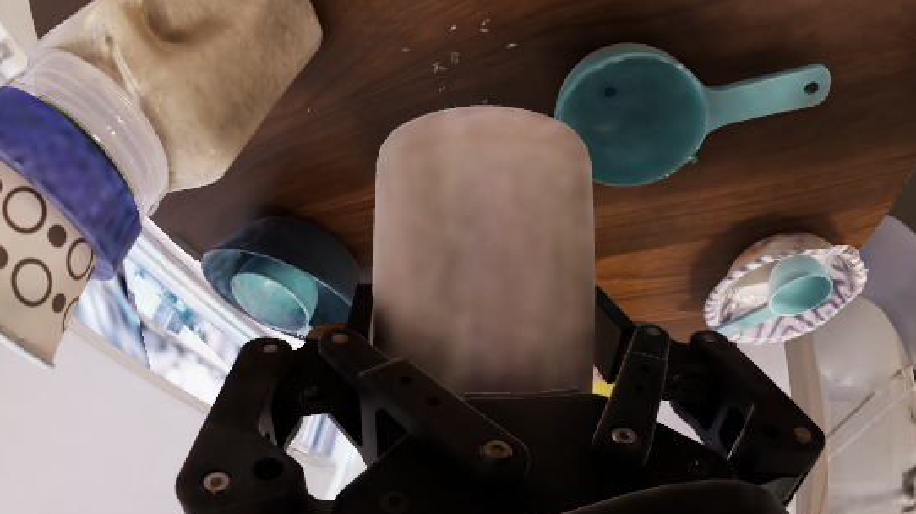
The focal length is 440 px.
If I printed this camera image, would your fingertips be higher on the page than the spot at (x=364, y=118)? no
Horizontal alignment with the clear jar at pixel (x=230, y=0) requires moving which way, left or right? left
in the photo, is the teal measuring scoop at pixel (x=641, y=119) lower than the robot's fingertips no
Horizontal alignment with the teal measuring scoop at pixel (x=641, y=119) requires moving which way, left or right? right
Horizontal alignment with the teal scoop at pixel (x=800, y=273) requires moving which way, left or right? right
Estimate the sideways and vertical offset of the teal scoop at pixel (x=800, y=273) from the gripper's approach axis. 261 mm right / 22 mm down
